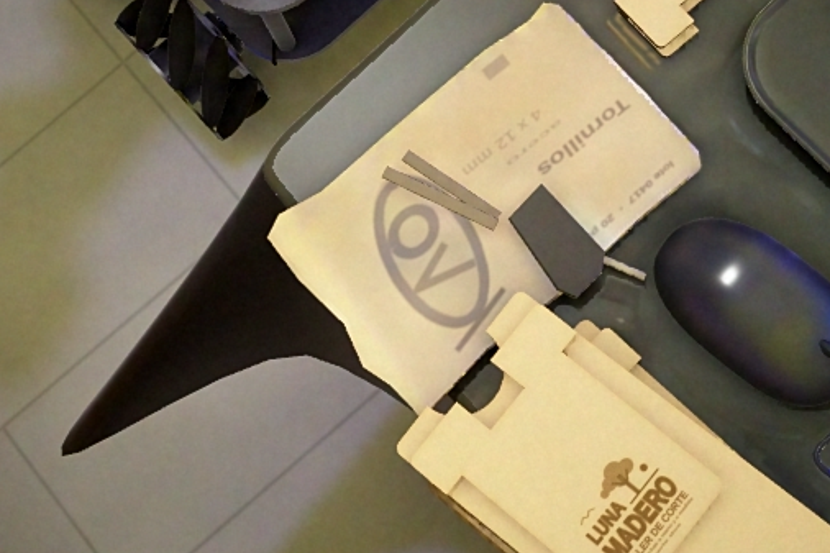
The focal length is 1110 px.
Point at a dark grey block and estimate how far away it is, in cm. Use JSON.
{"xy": [558, 242], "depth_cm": 50.7}
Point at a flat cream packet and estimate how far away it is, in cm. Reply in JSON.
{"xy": [601, 132], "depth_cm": 52.3}
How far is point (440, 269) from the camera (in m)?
0.512
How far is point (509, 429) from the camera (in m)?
0.470
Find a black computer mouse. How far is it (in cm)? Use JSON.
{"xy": [788, 347], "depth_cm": 47.4}
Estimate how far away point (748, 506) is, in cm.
45.8
